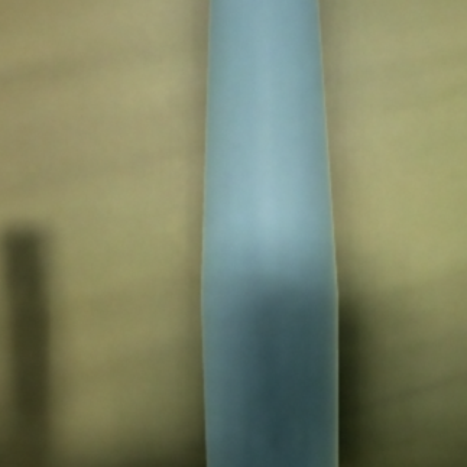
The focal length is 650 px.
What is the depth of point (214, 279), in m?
0.099
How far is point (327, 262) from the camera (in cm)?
10.0
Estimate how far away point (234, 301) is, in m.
0.097
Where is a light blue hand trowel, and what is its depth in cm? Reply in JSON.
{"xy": [252, 427], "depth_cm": 9.8}
